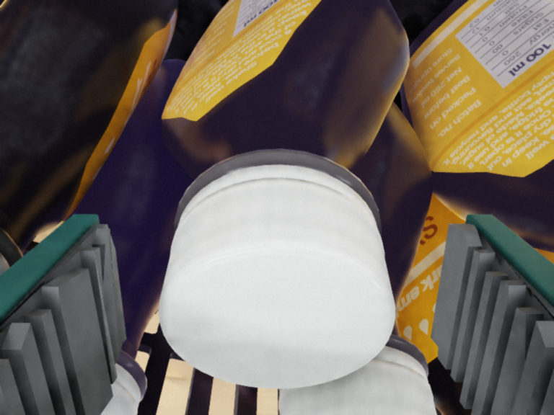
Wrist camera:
How far do I shift left or right to line up with the spot at (107, 51)?
Left by 4.4 cm.
How far do I shift left or right to line up with the spot at (415, 383)?
Right by 3.0 cm.
How far do I shift left or right to line up with the spot at (393, 174)?
Right by 3.4 cm.
